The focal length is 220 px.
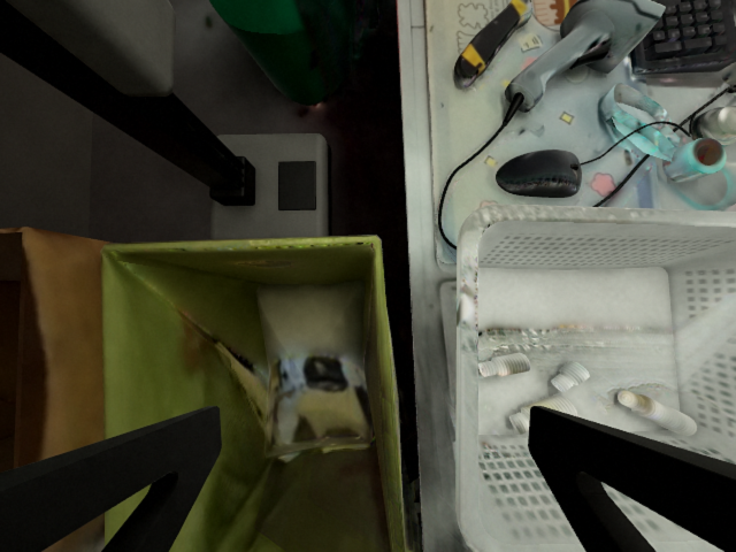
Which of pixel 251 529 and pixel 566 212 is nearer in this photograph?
pixel 566 212

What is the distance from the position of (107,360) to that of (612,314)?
704 mm

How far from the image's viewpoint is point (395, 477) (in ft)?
0.996

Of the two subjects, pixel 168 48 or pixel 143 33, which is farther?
pixel 168 48

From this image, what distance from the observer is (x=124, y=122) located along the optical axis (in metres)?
0.479

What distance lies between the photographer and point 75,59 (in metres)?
0.351

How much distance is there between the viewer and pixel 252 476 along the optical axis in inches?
23.22

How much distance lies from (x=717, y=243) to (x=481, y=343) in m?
0.271

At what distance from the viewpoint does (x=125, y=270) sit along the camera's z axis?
339mm

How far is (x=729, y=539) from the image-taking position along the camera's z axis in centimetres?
2.9

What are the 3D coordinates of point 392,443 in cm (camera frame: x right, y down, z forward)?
(3.4, 23.1, 30.7)

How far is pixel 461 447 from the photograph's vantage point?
203mm

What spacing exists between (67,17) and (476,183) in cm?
55.4

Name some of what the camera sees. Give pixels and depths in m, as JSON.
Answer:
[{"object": "grey barcode scanner", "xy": [597, 47], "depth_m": 0.299}, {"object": "black mouse", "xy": [550, 173], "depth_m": 0.291}, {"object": "small white bottle", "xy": [503, 369], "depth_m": 0.283}]

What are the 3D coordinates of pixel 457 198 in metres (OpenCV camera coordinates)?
(0.130, -0.113, 0.323)

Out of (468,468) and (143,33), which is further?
(143,33)

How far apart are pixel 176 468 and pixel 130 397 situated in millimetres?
430

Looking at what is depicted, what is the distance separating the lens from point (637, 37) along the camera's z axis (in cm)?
28.3
